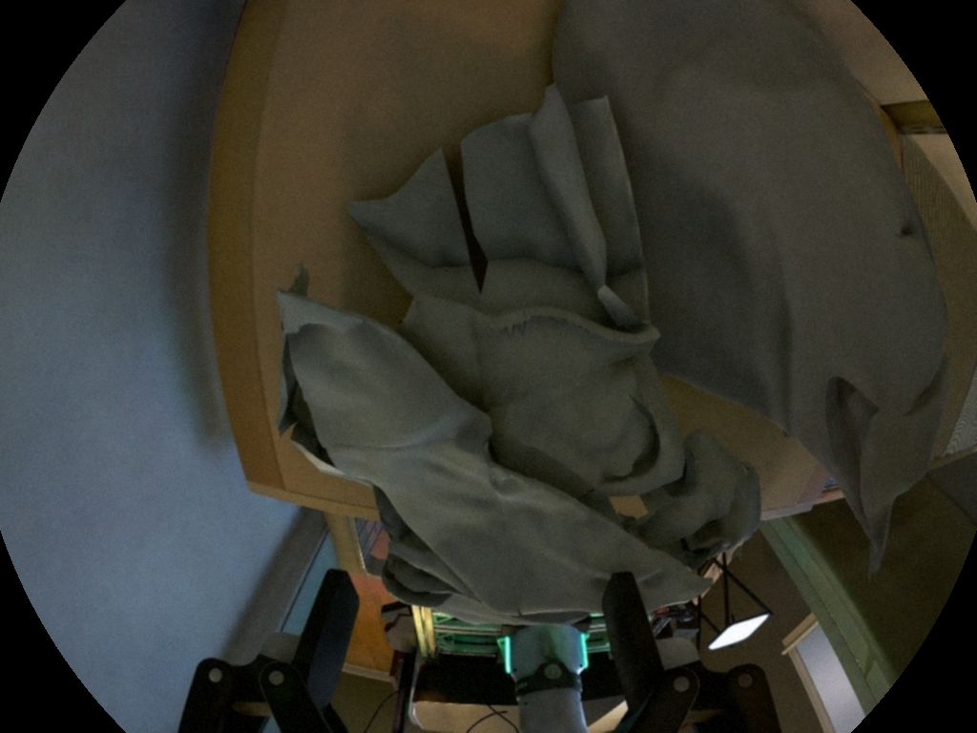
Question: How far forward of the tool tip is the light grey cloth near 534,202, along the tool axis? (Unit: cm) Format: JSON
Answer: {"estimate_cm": 8.6}

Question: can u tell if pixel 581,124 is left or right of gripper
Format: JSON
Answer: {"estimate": "right"}

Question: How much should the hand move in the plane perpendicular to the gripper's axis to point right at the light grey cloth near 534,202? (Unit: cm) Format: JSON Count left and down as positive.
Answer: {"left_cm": -2.4, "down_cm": -12.1}

